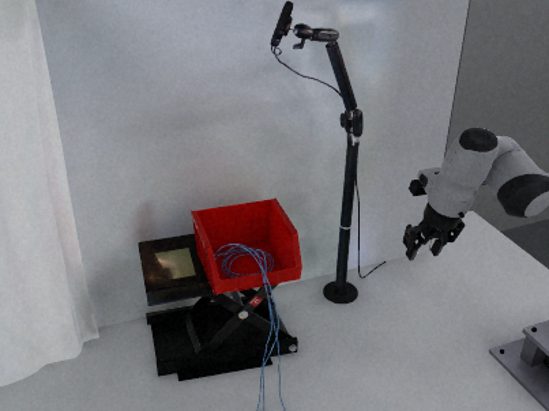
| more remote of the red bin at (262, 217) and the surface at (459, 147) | the red bin at (262, 217) |
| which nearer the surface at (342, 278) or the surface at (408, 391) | the surface at (408, 391) |
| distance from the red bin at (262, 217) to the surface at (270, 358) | 0.41 meters |
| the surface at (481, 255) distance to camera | 2.28 meters |
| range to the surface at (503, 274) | 2.19 meters |
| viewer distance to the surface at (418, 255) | 2.28 meters |
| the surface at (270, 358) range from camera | 1.84 meters |
